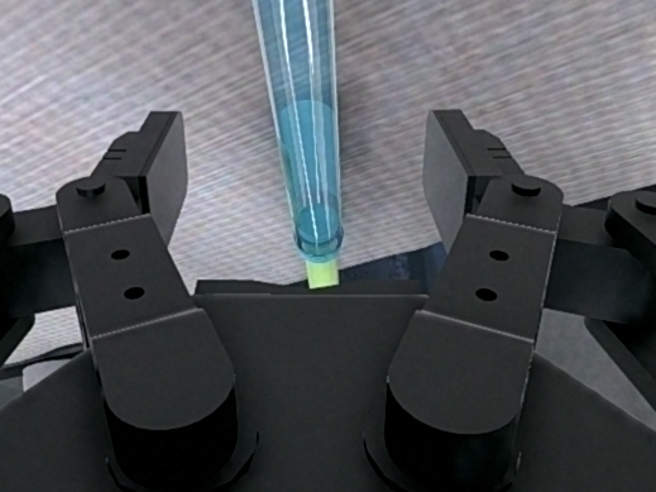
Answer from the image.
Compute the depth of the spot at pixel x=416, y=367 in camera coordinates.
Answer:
6.6 cm
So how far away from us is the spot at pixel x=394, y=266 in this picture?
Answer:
61.4 cm
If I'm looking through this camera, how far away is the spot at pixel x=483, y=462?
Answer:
6.1 cm
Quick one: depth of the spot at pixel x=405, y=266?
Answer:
61.2 cm
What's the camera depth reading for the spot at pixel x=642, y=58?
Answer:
27.5 cm
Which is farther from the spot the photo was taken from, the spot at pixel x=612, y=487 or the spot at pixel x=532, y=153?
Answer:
The spot at pixel x=532, y=153
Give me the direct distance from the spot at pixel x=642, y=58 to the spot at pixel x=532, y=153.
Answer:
7.7 cm
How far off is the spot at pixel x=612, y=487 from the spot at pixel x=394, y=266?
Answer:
54.9 cm
